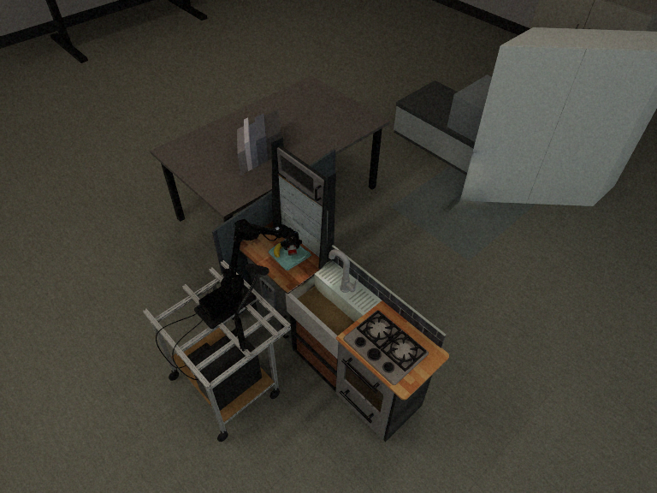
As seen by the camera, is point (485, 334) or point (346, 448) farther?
point (485, 334)

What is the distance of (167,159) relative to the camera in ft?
9.491

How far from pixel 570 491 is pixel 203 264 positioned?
7.294 ft

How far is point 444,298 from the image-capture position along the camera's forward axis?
2.948 metres

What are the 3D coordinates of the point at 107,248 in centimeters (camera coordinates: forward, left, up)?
(317.1, 136.8, -1.3)

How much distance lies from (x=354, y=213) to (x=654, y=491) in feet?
7.033

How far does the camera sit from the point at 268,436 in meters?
2.402

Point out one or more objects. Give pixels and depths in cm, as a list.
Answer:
- light blue towel (293,260): 241.7 cm
- oven door (352,383): 231.5 cm
- microwave door (298,179): 222.5 cm

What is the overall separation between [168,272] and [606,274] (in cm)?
262.2

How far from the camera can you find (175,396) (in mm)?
2527

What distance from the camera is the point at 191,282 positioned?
300.5 cm

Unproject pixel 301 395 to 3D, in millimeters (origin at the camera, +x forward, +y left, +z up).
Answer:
(2538, 133, -739)

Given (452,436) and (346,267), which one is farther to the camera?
(452,436)

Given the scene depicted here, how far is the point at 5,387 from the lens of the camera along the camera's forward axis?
8.366 ft

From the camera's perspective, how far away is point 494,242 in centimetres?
324.3

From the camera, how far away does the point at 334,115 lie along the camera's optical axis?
3.199 metres

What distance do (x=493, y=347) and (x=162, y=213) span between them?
221.3 cm
